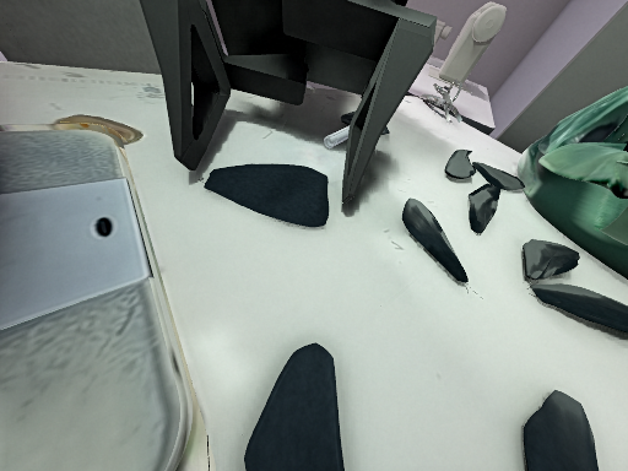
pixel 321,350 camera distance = 6.7cm
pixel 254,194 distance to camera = 10.8cm
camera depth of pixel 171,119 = 8.6cm
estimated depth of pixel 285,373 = 6.0cm
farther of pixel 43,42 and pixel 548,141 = Pixel 43,42
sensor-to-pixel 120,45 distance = 26.4cm
